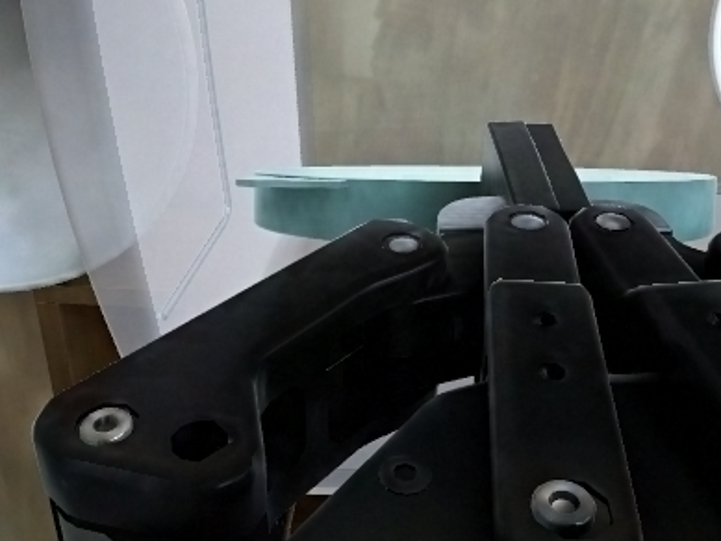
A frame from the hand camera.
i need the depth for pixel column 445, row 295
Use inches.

roughly 4.7 in

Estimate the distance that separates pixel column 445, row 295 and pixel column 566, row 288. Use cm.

roughly 2.1 cm

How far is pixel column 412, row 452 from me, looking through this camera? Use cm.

roughly 8.8 cm

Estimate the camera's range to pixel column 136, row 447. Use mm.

roughly 85 mm

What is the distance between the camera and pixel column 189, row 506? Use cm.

roughly 8.2 cm

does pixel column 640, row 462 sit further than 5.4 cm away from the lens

yes

